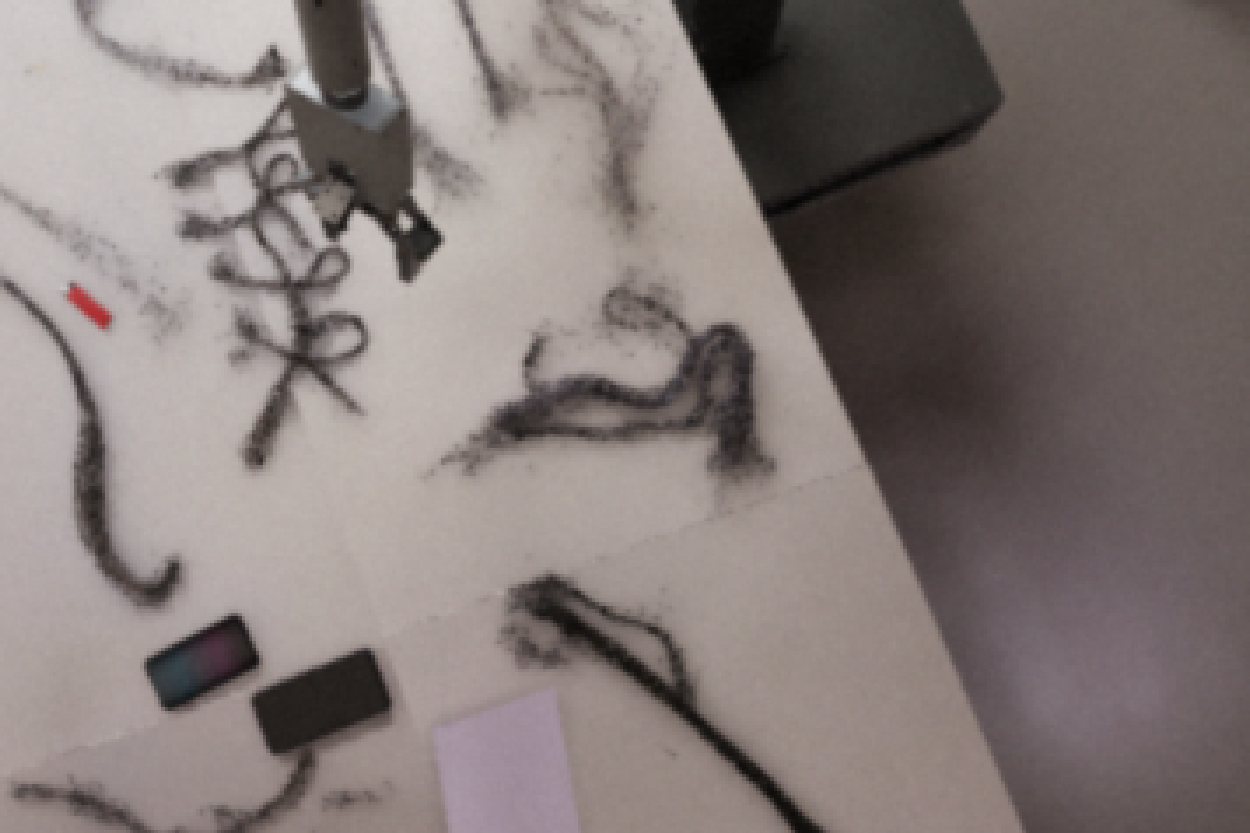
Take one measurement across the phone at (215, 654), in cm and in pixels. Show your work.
Physical size ≈ 13.8 cm
Edge pixels: (154, 685), (252, 637)
Size in the image = √((252 - 154)² + (685 - 637)²) = 109 px
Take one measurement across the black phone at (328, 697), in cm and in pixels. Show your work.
Physical size ≈ 16.1 cm
Edge pixels: (259, 726), (380, 676)
Size in the image = √((380 - 259)² + (726 - 676)²) = 131 px
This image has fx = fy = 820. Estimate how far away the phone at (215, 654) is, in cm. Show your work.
Distance from the camera = focal length × physical size / size in the image = 820 × 13.8 / 109 = 103.8 cm
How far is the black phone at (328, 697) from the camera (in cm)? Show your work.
Distance from the camera = focal length × physical size / size in the image = 820 × 16.1 / 131 = 100.8 cm
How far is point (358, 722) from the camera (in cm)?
98.5
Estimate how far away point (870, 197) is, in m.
1.67
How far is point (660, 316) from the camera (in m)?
0.97
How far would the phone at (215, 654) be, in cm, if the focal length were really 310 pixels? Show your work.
Distance from the camera = focal length × physical size / size in the image = 310 × 13.8 / 109 = 39.2 cm
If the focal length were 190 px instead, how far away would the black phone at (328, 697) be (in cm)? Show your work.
Distance from the camera = focal length × physical size / size in the image = 190 × 16.1 / 131 = 23.4 cm
